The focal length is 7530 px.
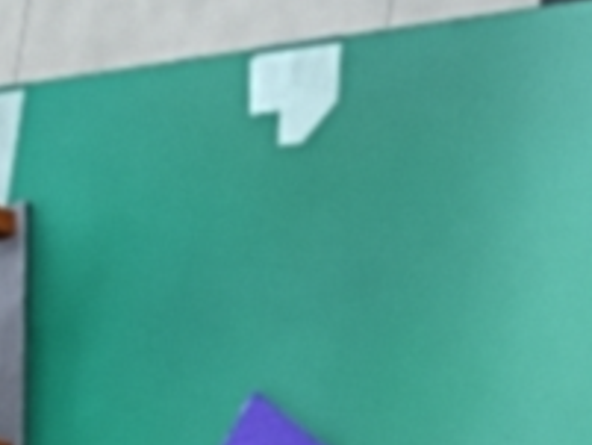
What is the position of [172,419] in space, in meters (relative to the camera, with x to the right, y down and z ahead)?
(-0.076, 0.121, 4.602)

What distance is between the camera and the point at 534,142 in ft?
14.508

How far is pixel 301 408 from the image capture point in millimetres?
4514

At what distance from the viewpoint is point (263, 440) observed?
4.501 metres

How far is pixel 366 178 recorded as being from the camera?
4.525 m

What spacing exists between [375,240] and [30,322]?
313mm

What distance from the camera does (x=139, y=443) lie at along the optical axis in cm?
461.9

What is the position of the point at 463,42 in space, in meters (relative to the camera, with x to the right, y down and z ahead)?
(0.100, -0.107, 4.492)

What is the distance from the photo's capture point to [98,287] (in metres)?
4.689

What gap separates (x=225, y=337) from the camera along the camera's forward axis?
4585mm

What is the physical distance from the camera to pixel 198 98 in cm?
466.4

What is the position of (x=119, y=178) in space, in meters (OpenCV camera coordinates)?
(-0.110, -0.028, 4.702)

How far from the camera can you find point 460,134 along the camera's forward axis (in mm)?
4472
